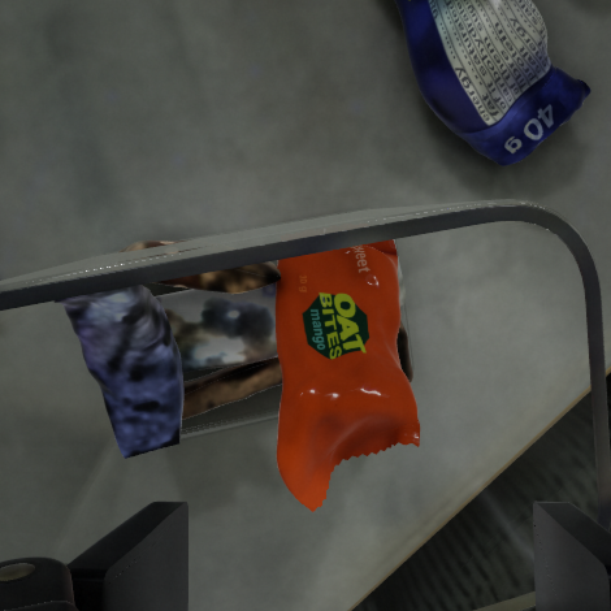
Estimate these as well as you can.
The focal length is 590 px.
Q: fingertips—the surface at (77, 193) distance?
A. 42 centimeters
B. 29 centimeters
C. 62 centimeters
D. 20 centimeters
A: D
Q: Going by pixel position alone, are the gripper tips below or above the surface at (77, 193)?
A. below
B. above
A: A
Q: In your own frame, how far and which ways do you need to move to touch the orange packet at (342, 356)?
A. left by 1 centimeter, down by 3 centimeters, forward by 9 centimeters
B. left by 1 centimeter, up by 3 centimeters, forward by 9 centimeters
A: B
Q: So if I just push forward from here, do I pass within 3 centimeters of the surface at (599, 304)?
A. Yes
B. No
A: B
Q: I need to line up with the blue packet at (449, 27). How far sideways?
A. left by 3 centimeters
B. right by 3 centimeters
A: B
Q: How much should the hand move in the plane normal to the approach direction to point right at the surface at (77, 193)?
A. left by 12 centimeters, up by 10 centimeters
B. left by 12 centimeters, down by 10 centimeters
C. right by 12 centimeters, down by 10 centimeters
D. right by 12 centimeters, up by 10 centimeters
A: A
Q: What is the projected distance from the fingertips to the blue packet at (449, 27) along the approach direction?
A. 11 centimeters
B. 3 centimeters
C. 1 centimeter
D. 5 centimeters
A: A
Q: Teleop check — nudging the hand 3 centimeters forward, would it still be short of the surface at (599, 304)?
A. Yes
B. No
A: B
